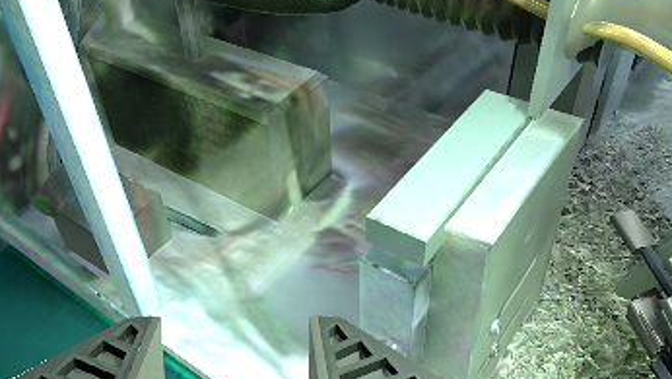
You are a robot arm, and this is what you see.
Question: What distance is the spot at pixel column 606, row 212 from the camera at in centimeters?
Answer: 28.7

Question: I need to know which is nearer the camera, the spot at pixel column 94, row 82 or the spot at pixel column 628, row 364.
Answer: spot at pixel column 628, row 364

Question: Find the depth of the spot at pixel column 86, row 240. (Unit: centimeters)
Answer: 26.1

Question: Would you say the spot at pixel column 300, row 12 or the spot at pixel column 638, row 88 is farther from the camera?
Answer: spot at pixel column 638, row 88

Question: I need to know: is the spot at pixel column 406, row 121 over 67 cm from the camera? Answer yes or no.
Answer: no

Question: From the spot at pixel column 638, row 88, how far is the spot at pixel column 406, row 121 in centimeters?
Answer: 12.4

